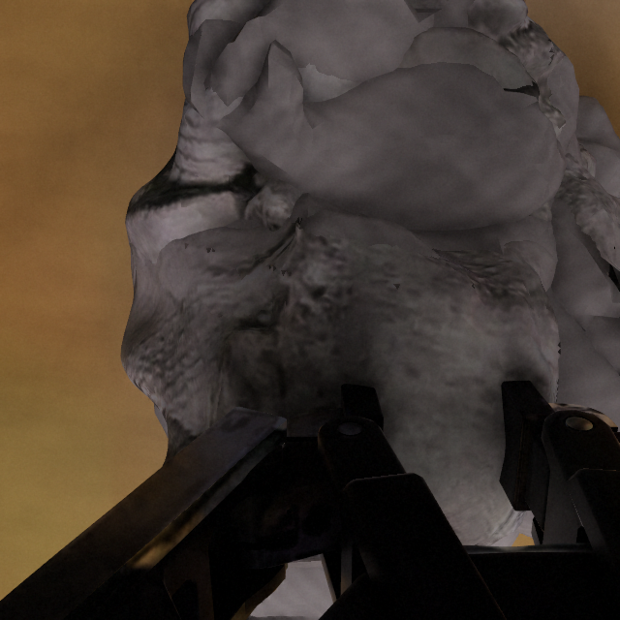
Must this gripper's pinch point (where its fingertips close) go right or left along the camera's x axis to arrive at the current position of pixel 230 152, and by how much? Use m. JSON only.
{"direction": "left", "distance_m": 0.046}

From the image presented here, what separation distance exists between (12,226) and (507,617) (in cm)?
28.2

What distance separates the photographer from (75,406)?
336mm

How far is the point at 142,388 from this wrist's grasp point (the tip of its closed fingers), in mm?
74

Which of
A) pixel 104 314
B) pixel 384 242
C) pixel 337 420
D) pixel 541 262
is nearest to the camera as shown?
pixel 337 420

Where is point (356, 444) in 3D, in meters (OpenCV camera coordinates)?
(0.008, 0.023, 0.121)

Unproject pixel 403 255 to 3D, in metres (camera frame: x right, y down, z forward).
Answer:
(0.020, -0.012, 0.152)

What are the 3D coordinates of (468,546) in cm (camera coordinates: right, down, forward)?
(2.3, 3.4, 10.0)

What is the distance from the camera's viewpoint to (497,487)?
6.02 inches

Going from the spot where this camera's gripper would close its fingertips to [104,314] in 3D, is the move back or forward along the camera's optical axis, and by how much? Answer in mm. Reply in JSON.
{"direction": "forward", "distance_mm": 147}

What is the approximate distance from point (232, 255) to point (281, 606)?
0.105 meters

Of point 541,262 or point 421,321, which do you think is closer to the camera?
point 421,321

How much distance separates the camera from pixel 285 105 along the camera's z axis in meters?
0.155

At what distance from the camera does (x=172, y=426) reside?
0.170 m

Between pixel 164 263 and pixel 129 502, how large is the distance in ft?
0.299

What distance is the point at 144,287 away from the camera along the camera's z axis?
0.651 feet

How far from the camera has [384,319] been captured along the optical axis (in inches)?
5.64

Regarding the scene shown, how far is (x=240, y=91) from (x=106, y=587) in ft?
0.370

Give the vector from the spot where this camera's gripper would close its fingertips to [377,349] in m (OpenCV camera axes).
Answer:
(-0.013, -0.011, -0.029)

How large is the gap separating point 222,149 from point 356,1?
0.046m

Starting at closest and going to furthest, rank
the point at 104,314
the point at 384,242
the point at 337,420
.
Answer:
the point at 337,420 < the point at 384,242 < the point at 104,314

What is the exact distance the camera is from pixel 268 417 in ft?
0.403

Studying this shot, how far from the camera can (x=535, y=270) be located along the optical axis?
172 millimetres

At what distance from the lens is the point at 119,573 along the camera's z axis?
0.085 metres

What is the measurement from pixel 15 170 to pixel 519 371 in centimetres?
24.0

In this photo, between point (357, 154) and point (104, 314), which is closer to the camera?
point (357, 154)

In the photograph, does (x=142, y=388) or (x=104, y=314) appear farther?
(x=104, y=314)
